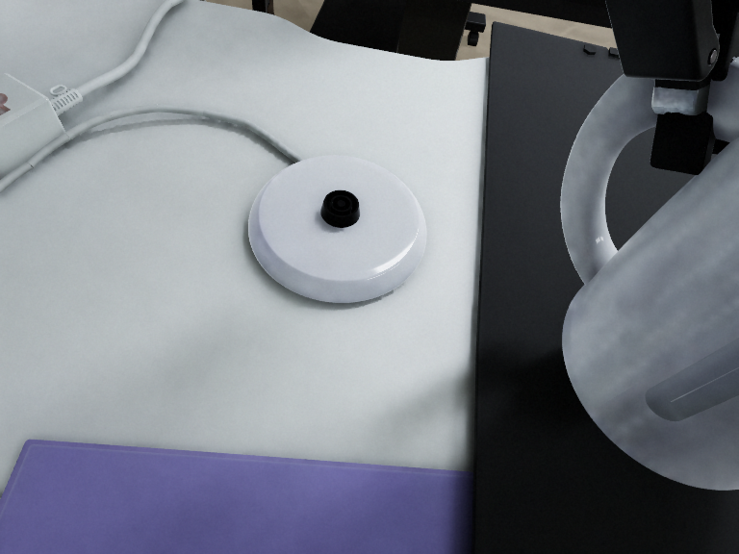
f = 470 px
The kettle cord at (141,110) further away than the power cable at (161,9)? no
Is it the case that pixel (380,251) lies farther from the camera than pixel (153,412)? yes
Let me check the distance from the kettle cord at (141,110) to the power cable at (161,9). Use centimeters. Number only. 14.6
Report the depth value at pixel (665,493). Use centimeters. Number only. 27.8
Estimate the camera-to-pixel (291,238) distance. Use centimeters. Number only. 33.7
